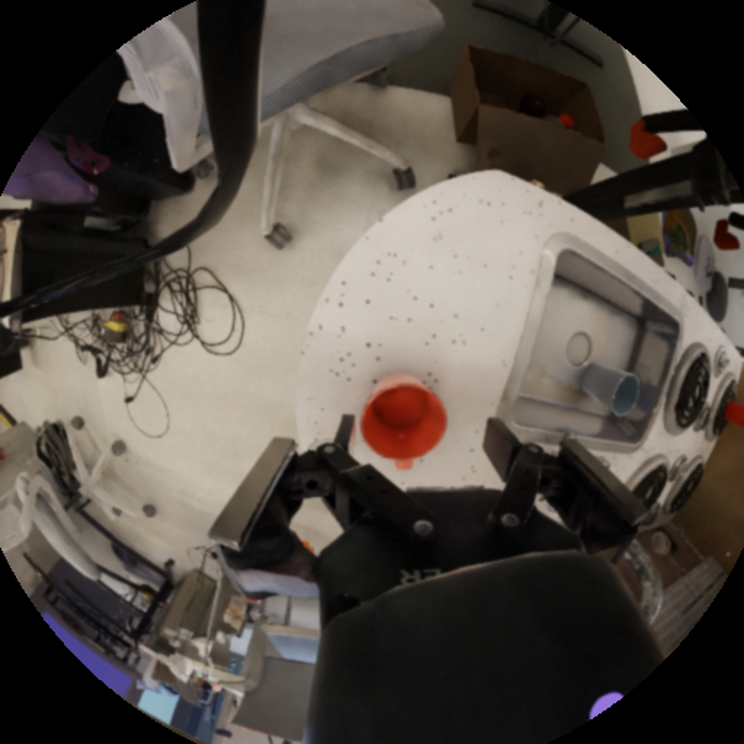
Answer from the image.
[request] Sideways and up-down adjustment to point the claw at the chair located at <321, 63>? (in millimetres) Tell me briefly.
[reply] Shift it 90 mm left and 362 mm up.
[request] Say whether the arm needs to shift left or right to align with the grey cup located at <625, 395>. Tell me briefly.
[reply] Right, judging by the image.
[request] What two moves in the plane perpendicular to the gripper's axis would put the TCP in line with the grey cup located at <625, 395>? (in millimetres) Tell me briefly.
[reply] The gripper should go 263 mm right and 18 mm down.
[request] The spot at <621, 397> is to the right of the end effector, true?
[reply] Yes
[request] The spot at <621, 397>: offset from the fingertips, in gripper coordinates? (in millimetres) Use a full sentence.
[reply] The gripper should go 260 mm right, 21 mm down and 80 mm forward.
